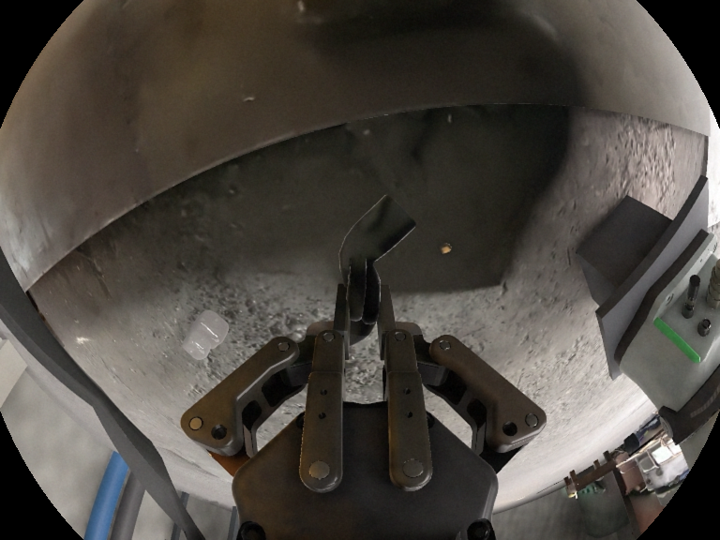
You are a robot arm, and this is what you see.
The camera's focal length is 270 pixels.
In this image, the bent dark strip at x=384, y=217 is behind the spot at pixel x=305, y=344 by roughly 33 mm.
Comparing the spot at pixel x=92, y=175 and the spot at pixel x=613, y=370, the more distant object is the spot at pixel x=613, y=370.
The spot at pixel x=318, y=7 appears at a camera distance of 144 mm.
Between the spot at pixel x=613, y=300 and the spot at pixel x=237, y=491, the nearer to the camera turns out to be the spot at pixel x=237, y=491.
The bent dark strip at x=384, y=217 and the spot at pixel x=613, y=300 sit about 240 mm from each other.
